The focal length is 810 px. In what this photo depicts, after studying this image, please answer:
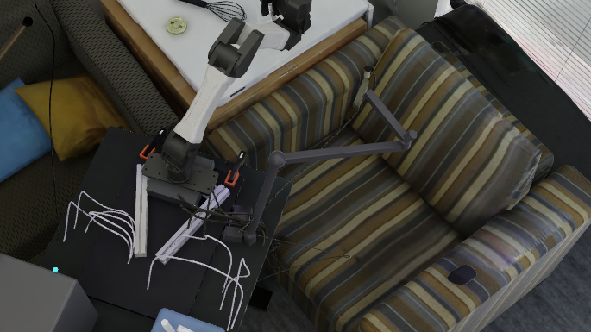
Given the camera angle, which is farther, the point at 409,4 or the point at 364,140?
the point at 409,4

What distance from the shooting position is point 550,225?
2298 millimetres

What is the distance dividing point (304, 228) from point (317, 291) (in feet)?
0.657

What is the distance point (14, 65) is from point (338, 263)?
121.5 cm

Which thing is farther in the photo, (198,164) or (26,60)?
(26,60)

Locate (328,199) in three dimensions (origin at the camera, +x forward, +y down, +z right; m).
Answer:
(2.520, 0.104, 0.100)

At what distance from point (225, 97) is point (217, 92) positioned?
1.334 feet

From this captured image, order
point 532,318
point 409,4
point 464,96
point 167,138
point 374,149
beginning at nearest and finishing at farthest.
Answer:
point 374,149 → point 167,138 → point 464,96 → point 532,318 → point 409,4

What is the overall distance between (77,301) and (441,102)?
117.3 cm

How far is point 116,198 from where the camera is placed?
2181mm

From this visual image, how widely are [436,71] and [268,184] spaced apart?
2.438 ft

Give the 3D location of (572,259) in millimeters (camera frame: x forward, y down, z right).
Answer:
(2918, 326, 967)

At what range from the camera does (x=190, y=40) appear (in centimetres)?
250.9

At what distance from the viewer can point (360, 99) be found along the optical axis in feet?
6.375

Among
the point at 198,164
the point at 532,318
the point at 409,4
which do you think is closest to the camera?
the point at 198,164

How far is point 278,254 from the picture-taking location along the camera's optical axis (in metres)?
2.479

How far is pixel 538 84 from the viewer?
267.2 cm

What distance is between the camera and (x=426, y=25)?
9.250 feet

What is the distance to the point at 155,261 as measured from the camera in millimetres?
2083

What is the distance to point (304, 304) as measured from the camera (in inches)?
105.80

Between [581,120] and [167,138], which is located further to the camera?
[581,120]

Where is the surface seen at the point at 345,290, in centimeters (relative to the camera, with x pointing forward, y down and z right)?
(239.1, 36.2, 14.5)

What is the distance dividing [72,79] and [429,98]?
3.782 ft
